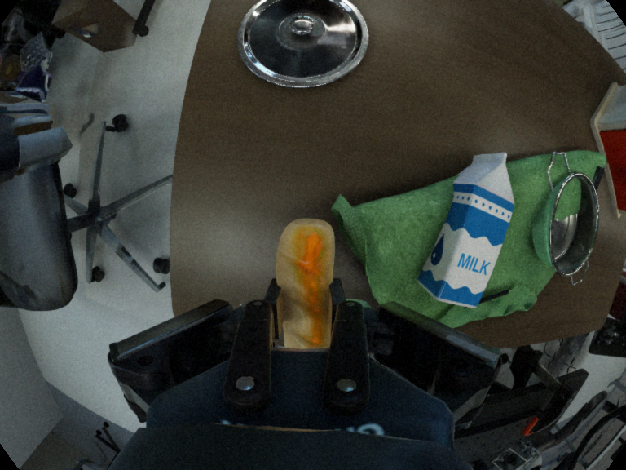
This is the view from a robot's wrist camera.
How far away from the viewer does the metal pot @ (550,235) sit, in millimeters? 148
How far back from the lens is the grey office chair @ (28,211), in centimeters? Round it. 35
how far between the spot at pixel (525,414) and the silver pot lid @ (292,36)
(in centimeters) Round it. 50
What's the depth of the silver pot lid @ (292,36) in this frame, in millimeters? 150
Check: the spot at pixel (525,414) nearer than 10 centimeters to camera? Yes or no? No
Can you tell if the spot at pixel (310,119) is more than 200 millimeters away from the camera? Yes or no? No
